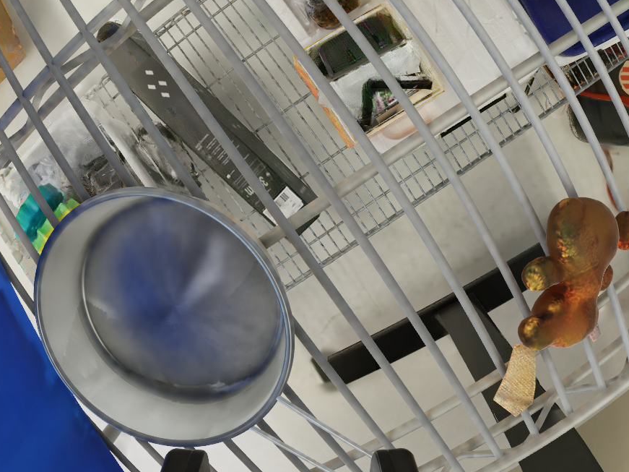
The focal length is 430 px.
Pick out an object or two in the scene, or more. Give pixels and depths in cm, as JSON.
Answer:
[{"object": "brown toy", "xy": [590, 228], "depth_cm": 12.4}, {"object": "silver pan", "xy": [133, 285], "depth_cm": 15.9}]

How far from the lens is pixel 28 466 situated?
0.122 m

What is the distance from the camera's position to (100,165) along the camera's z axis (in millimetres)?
603

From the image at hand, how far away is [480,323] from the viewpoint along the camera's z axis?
6.28 inches

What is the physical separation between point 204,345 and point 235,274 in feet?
0.110

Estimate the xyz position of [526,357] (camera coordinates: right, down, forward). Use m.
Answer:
(0.085, 0.047, 0.153)

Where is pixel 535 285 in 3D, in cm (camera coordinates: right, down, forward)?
(7.5, 1.6, 13.3)

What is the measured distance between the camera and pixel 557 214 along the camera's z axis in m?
0.130

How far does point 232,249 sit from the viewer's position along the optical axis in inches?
6.10

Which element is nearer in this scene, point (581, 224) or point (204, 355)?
point (581, 224)

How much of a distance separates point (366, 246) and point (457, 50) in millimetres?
485

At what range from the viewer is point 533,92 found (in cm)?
68.8

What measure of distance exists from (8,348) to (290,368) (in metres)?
0.118

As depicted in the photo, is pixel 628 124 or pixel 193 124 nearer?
pixel 628 124

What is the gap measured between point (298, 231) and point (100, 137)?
0.488 metres

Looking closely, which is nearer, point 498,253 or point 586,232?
point 586,232

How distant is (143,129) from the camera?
695 mm

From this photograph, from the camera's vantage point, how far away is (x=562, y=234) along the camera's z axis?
0.418 ft
